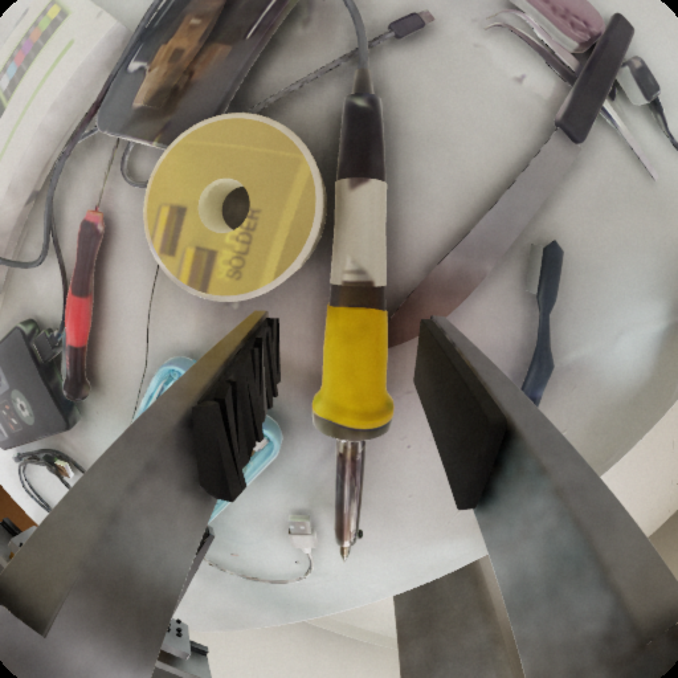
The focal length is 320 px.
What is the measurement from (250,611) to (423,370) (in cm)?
30.6

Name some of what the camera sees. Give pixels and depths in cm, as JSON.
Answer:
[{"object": "dark slender utensil", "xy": [551, 258], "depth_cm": 10.2}, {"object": "white usb cable", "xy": [301, 536], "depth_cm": 16.1}, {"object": "tweezers", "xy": [544, 37], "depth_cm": 7.4}, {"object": "solder spool", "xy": [250, 269], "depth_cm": 9.9}]

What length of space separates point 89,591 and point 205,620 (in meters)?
0.394

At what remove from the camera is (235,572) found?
191mm

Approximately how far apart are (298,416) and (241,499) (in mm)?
71

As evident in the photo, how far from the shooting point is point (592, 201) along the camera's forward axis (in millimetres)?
105

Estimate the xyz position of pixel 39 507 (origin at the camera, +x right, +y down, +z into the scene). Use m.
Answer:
(-0.312, 0.176, 0.197)

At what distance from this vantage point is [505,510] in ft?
0.117

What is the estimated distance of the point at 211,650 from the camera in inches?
34.89

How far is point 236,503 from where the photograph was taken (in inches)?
6.45

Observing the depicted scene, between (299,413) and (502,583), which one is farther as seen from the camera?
(299,413)

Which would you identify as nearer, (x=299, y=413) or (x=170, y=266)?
(x=170, y=266)

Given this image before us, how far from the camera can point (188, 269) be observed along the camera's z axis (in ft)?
0.324

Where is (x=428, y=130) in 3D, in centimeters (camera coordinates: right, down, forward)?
(3.4, -7.9, 10.1)

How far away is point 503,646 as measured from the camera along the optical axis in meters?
0.212

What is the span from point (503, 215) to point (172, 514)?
131mm

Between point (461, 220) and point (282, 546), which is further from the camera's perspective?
point (282, 546)

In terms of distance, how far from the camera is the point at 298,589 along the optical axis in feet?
0.650
